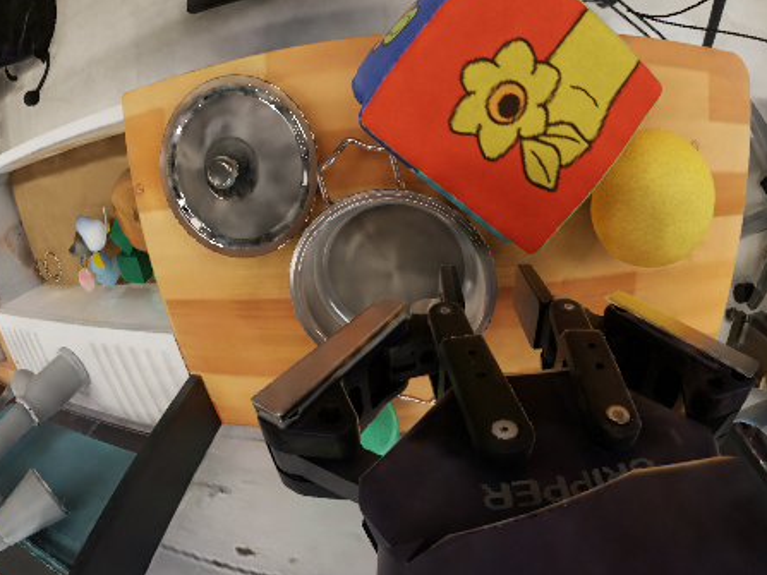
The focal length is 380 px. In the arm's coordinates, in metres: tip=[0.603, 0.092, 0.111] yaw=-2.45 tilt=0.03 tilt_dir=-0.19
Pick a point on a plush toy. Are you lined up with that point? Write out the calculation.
Plush toy: at (91, 236)
Where the gripper would land: (479, 265)
Error right in the image ≈ -0.334 m
Error up in the image ≈ -0.013 m (measured parallel to the ground, though from here the point appears above the landing spot)
Image right, in the arm's axes = (cos(yaw), sin(yaw)) = (cos(-2.45), sin(-2.45)) = (-0.770, -0.638)
Image up, in the arm's axes = (-sin(yaw), cos(yaw)) = (0.638, -0.770)
Move = error right · image right + error up · image up = -0.334 · (-0.770, -0.638) + (-0.013) · (0.638, -0.770) = (0.249, 0.223) m
Target = tip + move = (0.603, 0.092) + (0.249, 0.223) = (0.852, 0.315) m
Length of the move = √(0.249² + 0.223²) = 0.334 m
Lined up (within 0.02 m)? 0.334 ≥ 0.02, so no
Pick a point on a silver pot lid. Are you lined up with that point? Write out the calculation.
Silver pot lid: at (265, 163)
Where the gripper would land: (479, 265)
Error right in the image ≈ -0.110 m
Error up in the image ≈ 0.049 m
Image right, in the arm's axes = (cos(yaw), sin(yaw)) = (cos(-2.45), sin(-2.45)) = (-0.770, -0.638)
Image up, in the arm's axes = (-sin(yaw), cos(yaw)) = (0.638, -0.770)
Move = error right · image right + error up · image up = -0.110 · (-0.770, -0.638) + 0.049 · (0.638, -0.770) = (0.116, 0.032) m
Target = tip + move = (0.603, 0.092) + (0.116, 0.032) = (0.719, 0.124) m
Length of the move = √(0.116² + 0.032²) = 0.120 m
Lined up (within 0.02 m)? 0.120 ≥ 0.02, so no
